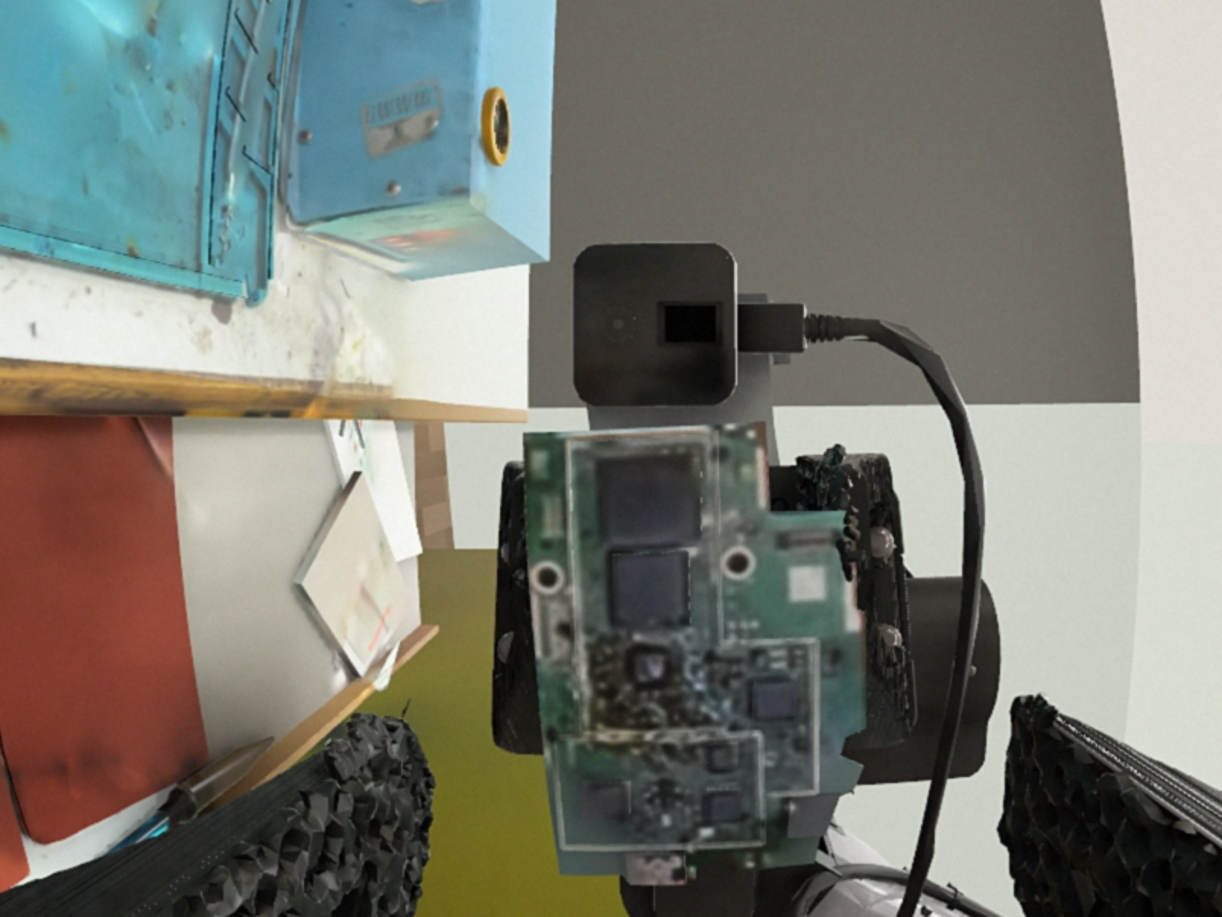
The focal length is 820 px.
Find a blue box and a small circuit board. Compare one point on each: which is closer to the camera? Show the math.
Blue box: at (379, 146), depth ≈ 29.6 cm
Small circuit board: at (649, 692), depth ≈ 10.9 cm
Comparison: 10.9 < 29.6
Answer: small circuit board
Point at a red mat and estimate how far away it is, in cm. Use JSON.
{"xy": [60, 686], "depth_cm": 20.0}
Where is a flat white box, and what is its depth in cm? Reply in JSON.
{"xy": [365, 575], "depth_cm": 46.5}
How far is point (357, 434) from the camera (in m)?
0.473
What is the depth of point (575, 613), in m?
0.110
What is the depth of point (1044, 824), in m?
0.076
